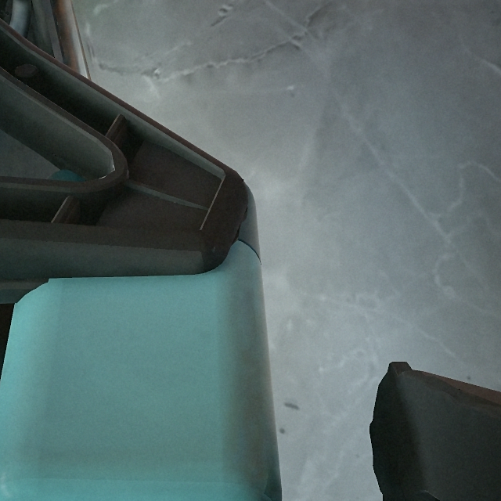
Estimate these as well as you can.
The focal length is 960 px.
> gripper pushed 10 cm where it points... still short of the spot at (434,253)? Yes or no?
yes
> What lateral offset separates the spot at (265,268) from the gripper's fingertips in cm?
right: 4.5 cm
> how much further forward from the jaw tips to the spot at (265,268)
Measure in cm.
approximately 24.1 cm
> Could you tell me how far to the left or right the spot at (434,253) is from the fingers in cm?
right: 9.6 cm
